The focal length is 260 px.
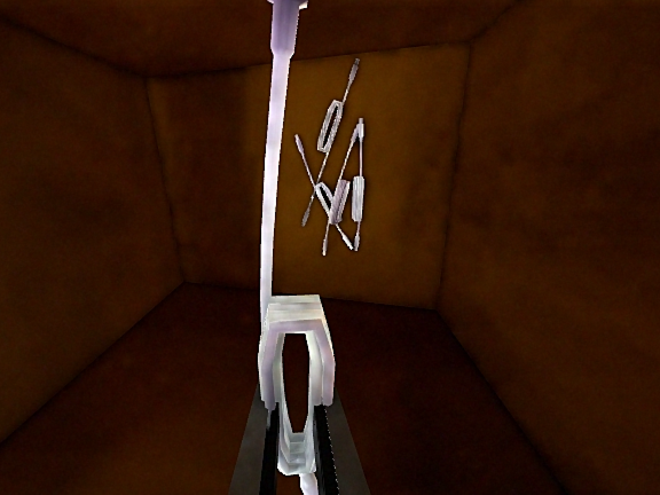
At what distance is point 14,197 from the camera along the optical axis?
19.8cm

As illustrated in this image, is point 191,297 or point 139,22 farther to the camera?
point 191,297

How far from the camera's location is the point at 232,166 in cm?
42.6

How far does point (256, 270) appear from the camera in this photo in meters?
0.491

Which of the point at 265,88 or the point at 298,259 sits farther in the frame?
the point at 298,259

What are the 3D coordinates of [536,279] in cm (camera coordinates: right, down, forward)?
(19.0, 3.0, 28.5)

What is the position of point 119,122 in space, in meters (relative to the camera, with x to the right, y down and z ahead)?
(-0.303, -0.178, 0.324)

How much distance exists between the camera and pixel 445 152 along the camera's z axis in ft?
1.426

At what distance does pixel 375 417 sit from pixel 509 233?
247 millimetres

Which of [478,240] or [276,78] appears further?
[478,240]

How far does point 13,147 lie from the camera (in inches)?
7.77

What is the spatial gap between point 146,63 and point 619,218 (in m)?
0.519

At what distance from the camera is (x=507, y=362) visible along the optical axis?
0.331 meters

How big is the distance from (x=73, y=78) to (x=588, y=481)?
0.623m

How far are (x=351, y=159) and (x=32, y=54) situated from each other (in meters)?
0.394

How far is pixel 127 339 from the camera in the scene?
325mm

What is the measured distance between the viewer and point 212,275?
1.614 feet
